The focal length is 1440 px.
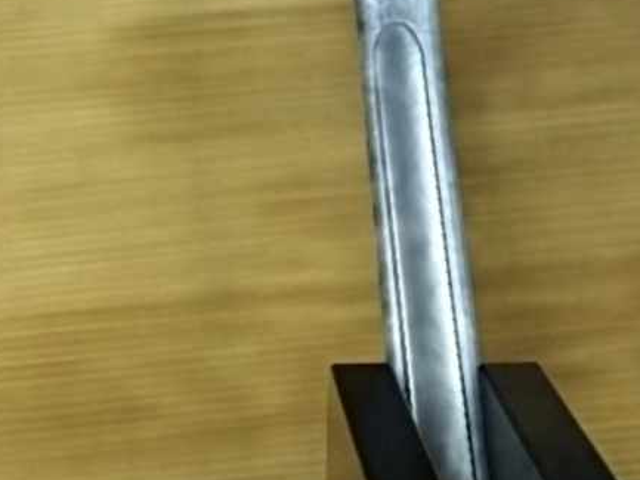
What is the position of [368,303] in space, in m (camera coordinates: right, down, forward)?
(0.008, 0.010, 0.234)

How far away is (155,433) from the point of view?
0.725 feet

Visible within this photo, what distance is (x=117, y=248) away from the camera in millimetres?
233

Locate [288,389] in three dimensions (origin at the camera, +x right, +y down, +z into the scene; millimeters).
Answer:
(-5, 23, 226)

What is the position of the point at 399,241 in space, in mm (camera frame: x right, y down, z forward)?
(10, 0, 176)

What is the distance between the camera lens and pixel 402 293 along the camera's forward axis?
17.3 centimetres

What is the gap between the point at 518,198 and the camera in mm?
245

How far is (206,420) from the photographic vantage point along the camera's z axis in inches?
8.77

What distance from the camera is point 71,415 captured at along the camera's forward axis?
0.220 meters

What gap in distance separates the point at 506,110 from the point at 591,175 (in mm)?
18

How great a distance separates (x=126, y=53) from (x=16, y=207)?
0.035 meters

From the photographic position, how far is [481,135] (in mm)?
249

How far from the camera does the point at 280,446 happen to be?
0.730 ft

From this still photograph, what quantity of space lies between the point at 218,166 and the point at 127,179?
0.61 inches

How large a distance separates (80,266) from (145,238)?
1.2cm

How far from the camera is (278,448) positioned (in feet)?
0.730
